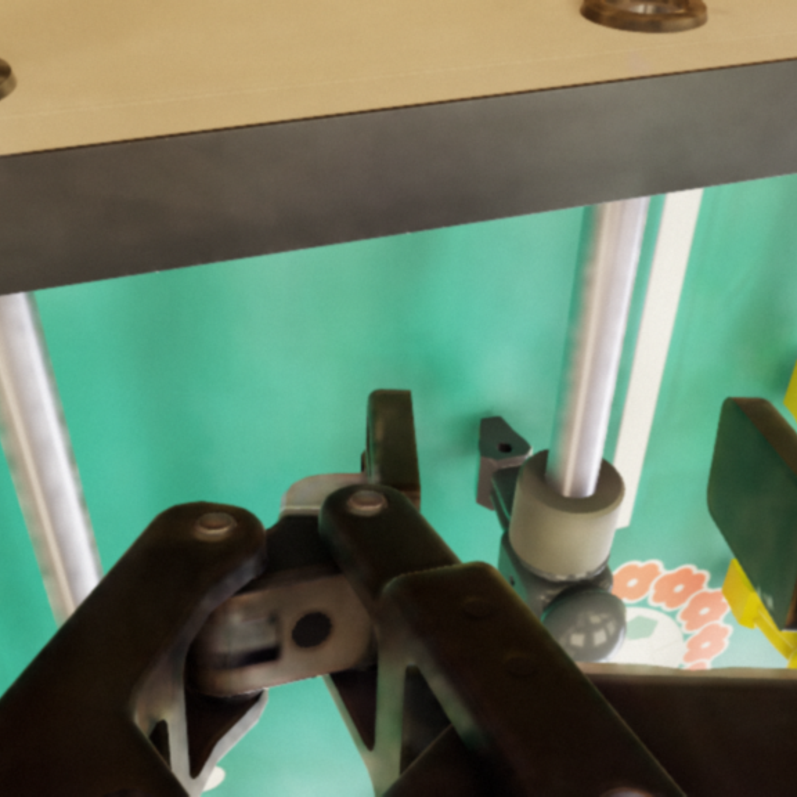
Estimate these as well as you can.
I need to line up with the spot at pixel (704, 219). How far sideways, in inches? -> right: 3.4
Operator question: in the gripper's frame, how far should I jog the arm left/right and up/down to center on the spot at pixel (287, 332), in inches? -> left: 2.4; down: 1.6
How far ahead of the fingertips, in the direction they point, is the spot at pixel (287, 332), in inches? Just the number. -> 6.3
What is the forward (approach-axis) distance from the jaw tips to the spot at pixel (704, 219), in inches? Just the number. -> 7.9
